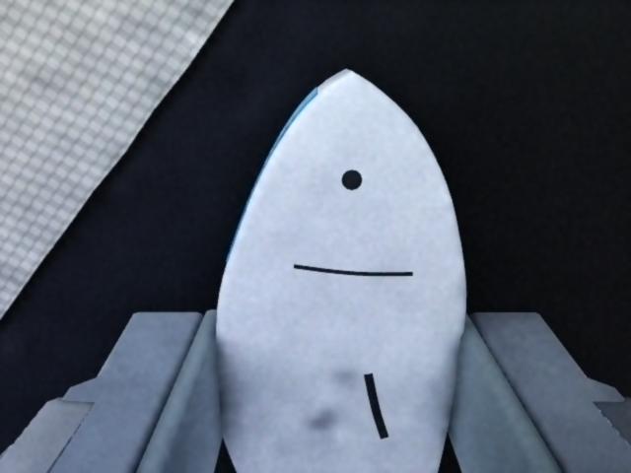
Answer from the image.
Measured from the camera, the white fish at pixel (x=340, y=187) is 6 cm away.
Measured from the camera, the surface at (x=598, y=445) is 5 cm away.
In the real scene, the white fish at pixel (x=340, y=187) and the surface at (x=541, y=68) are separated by 5 cm, point to point.
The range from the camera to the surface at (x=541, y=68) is 9 cm.
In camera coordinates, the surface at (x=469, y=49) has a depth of 9 cm.
